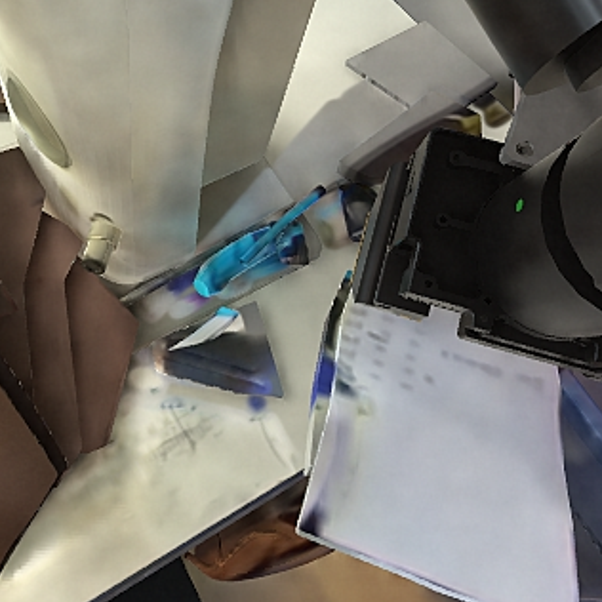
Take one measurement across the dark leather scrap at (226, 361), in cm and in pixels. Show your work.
Physical size ≈ 6.3 cm
Endpoints: (174, 377), (270, 348)
Size in pixels = sqrt((270 - 174)^2 + (377 - 348)^2) = 100 px
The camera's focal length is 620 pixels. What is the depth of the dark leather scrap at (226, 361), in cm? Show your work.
Distance from the camera = focal length * physical size / size in pixels = 620 * 6.3 / 100 = 39.1 cm
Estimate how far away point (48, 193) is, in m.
0.367
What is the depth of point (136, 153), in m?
0.275
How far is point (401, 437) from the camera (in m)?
0.256
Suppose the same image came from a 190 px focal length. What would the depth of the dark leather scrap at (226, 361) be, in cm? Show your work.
Distance from the camera = focal length * physical size / size in pixels = 190 * 6.3 / 100 = 12.0 cm
